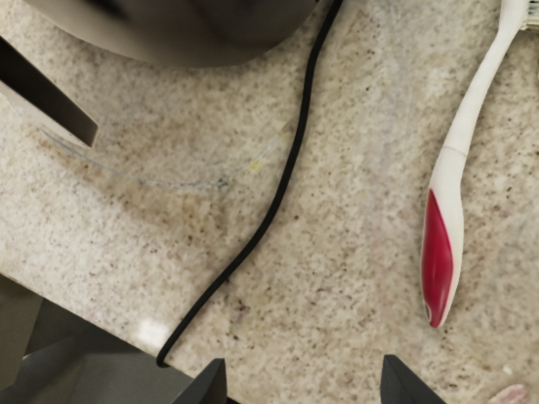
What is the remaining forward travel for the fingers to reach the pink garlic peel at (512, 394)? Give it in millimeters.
99 mm
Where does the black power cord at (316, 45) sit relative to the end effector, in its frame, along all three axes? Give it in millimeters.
10 mm right; 89 mm up; 200 mm forward
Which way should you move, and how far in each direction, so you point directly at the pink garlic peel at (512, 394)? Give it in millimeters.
132 mm right; 113 mm down
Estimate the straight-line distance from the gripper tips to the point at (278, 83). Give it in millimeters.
214 mm
